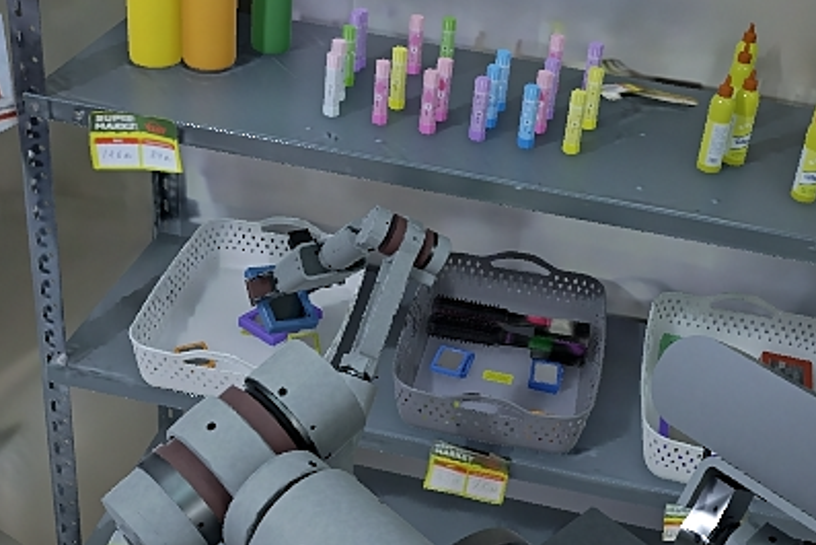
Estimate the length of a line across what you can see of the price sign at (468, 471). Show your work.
True span ≈ 10.3 cm
Edges: (427, 462), (507, 481)
Span in pixels = √((507 − 427)² + (481 − 462)²) = 82 px
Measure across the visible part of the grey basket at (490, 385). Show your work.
True span ≈ 27.4 cm
Edges: (403, 327), (601, 367)
Span in pixels = √((601 − 403)² + (367 − 327)²) = 202 px
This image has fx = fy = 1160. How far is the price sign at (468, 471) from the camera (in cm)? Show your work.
Depth = focal length × true span / span in pixels = 1160 × 10.3 / 82 = 145.7 cm
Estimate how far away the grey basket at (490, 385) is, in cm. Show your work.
Depth = focal length × true span / span in pixels = 1160 × 27.4 / 202 = 157.3 cm
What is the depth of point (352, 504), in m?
0.724
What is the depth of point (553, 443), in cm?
144.0
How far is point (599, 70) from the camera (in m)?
1.374
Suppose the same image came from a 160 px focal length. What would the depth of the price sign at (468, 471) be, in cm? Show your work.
Depth = focal length × true span / span in pixels = 160 × 10.3 / 82 = 20.1 cm
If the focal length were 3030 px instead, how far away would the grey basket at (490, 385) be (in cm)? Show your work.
Depth = focal length × true span / span in pixels = 3030 × 27.4 / 202 = 411.0 cm
